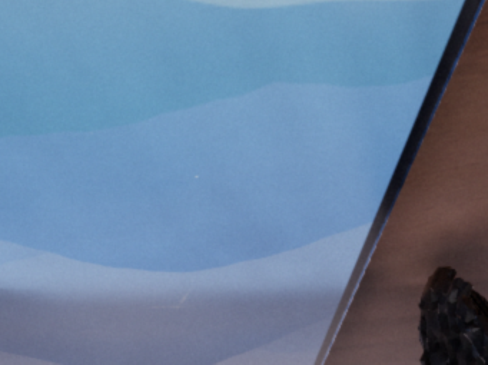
**how far is the spot at (474, 236) away from the gripper tips**
About 55 mm.

**Looking down from my wrist, is the spot at (371, 361) off to my left? (yes/no)**
No.

